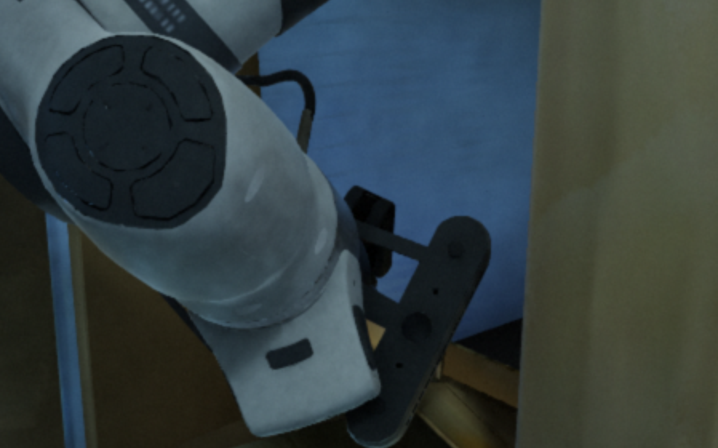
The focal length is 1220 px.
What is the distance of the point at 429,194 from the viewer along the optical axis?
1103 mm

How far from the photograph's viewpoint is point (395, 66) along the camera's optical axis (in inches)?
40.99

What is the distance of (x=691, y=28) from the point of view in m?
0.48

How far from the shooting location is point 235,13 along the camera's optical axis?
50.9 centimetres

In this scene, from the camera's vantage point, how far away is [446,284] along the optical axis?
58.4 cm

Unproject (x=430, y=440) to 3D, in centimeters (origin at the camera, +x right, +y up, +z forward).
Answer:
(5.6, -16.7, 93.0)

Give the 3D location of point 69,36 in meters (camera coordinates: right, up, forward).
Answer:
(-0.107, 0.069, 0.463)

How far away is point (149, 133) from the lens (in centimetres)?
43.4

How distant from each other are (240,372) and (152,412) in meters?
0.40

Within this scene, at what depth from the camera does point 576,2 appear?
1.678ft

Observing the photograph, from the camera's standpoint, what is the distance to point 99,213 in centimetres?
43.5

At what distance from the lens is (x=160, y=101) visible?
43.5 centimetres

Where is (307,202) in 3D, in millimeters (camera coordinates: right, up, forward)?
(-21, 8, 500)
